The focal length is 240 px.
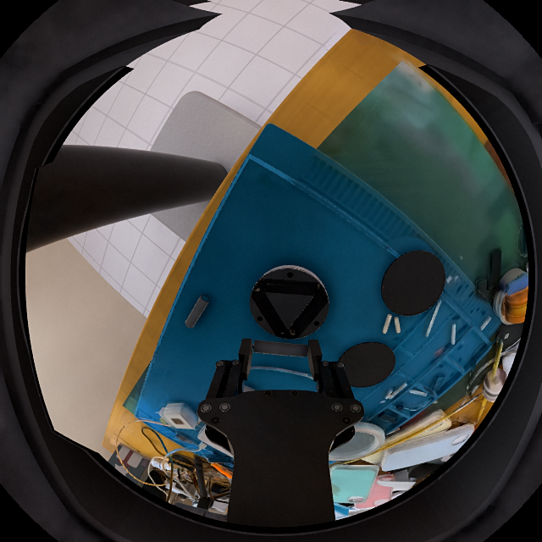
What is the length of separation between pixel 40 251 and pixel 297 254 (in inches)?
66.02

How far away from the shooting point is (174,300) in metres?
0.24

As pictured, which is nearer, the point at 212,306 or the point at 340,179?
the point at 340,179

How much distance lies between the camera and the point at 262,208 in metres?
0.19

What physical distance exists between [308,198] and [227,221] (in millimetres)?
73

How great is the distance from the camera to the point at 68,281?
103.7cm

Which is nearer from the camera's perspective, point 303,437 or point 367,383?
point 303,437

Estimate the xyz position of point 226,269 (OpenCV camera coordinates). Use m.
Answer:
(-0.041, -0.001, 0.218)

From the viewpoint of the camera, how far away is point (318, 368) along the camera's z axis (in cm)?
14.8

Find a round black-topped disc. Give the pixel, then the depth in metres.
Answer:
(294,301), 0.190 metres

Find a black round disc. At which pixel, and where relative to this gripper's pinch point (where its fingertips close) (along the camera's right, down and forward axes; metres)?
[424, 288], offset (0.135, -0.045, 0.009)

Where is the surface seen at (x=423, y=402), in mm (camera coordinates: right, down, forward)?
(206, 178, 240)

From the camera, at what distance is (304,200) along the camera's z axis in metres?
0.19

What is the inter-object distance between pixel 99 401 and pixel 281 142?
116.8cm

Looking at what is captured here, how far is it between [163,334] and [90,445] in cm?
90.4

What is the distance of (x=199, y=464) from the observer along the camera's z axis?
380mm

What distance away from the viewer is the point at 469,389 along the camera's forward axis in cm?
22.8

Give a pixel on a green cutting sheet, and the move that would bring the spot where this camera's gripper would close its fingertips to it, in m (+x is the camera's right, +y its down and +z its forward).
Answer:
(484, 215), offset (0.199, -0.114, -0.020)

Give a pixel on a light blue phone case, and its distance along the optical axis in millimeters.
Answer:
(447, 440), 239 millimeters

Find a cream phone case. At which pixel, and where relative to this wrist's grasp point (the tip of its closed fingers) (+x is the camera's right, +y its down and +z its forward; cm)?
[409,430], offset (19.8, 17.6, 7.6)

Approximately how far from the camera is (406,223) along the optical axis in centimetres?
17.7

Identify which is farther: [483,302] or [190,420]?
[190,420]

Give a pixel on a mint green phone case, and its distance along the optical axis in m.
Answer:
(351, 483), 0.310 m
